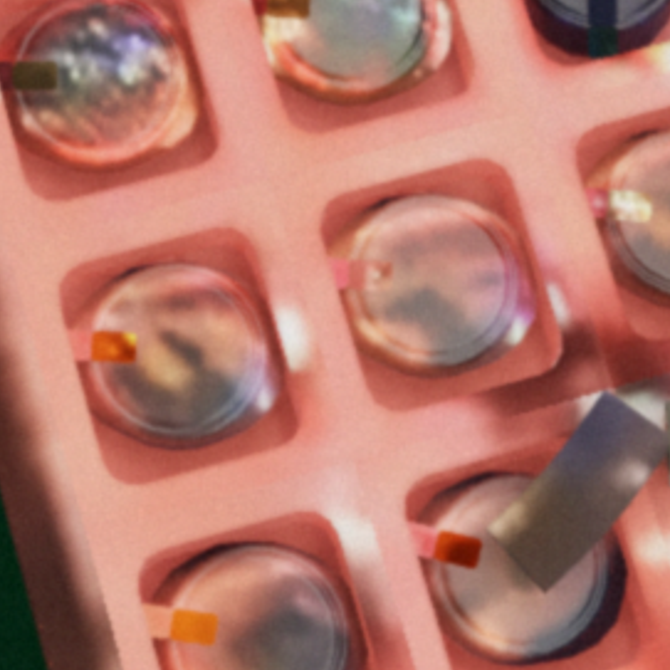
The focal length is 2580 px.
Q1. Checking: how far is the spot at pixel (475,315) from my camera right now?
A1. ~644 mm

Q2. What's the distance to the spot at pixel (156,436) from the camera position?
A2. ~633 mm

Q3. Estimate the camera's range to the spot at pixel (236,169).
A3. ~642 mm

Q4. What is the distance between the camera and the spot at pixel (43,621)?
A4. ~615 mm

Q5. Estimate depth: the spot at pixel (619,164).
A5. ~655 mm

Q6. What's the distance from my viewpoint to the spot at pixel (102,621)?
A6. ~616 mm

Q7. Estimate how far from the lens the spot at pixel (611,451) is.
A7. ~624 mm

